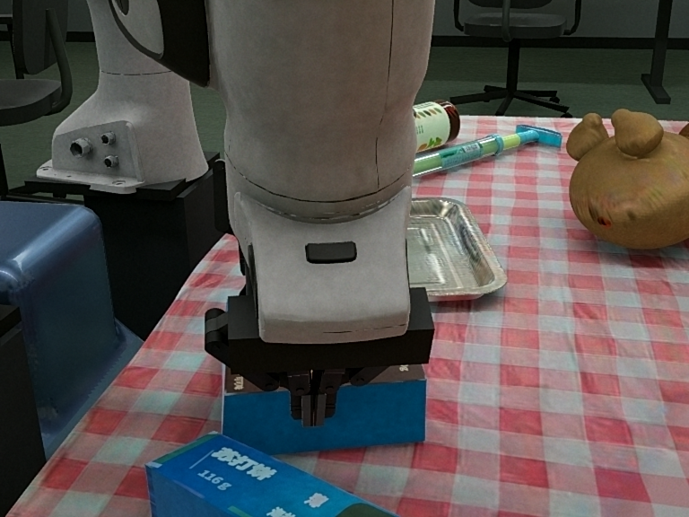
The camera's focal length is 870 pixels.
- camera to the brown plush toy near (640,187) distance pls
[mm] Just the number.
= 828
- camera to the spot at (295,248) distance pls
[mm] Just the number.
= 366
- camera to the spot at (378,489) distance pls
[mm] Just the number.
= 552
